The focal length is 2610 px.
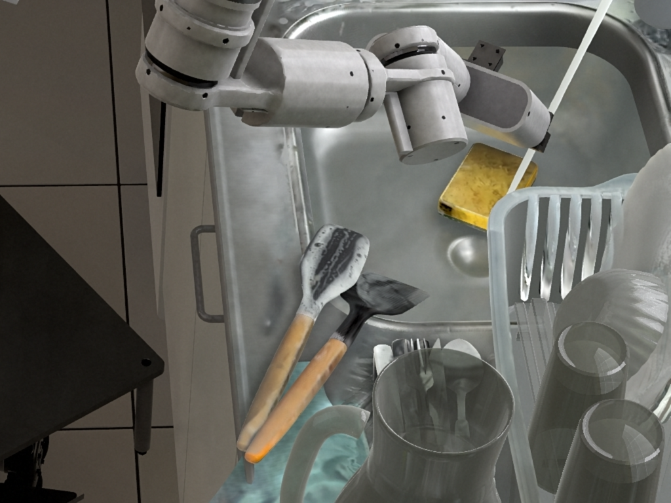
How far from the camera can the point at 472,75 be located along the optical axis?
7.608 ft

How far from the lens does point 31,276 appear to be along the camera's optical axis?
315.1 centimetres

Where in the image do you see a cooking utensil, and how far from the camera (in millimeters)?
[319, 266], 2333 millimeters

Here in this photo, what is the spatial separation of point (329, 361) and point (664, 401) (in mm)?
297

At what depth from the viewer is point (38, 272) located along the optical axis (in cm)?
315.5

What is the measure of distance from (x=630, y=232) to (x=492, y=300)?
16.1 centimetres

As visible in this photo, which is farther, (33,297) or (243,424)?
(33,297)

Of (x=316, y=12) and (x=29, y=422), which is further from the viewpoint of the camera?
(x=29, y=422)

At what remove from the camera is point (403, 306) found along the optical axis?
2.33 metres

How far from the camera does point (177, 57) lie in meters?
1.96

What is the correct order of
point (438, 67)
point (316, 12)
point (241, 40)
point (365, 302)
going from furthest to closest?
point (316, 12) > point (365, 302) > point (438, 67) > point (241, 40)

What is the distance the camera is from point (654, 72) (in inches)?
101.19

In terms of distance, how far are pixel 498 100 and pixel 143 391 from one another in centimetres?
91.8

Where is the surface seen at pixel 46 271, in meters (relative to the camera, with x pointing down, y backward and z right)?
(0.024, -3.158, -0.350)

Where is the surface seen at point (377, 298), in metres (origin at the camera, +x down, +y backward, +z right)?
(0.042, -2.330, 0.038)

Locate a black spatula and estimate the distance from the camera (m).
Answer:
(395, 297), 2.342 m

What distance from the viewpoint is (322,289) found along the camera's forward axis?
2316mm

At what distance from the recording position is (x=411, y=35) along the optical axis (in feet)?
7.12

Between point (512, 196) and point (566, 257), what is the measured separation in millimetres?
80
